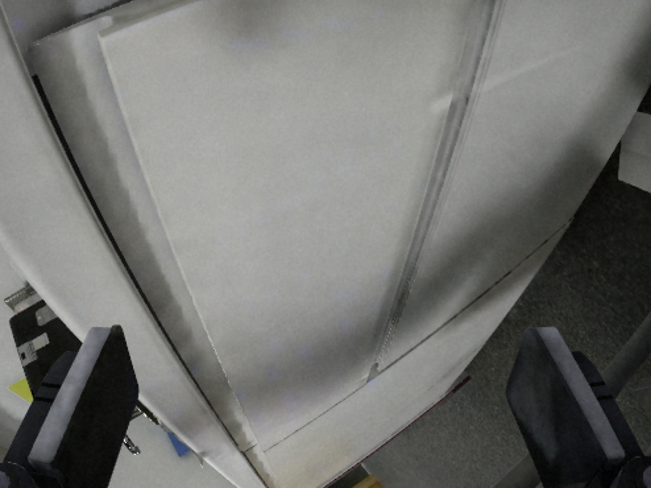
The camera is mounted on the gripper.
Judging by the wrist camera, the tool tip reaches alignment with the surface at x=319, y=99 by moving up.
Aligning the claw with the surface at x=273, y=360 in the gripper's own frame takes 32 millimeters to the left and 203 millimeters down.
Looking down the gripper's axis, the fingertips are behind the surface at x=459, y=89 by 216 millimeters.
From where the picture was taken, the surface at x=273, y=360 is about 383 millimeters away.
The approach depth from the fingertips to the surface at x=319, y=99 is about 118 millimeters.
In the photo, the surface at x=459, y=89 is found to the right of the gripper.
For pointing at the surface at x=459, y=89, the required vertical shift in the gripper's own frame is up.
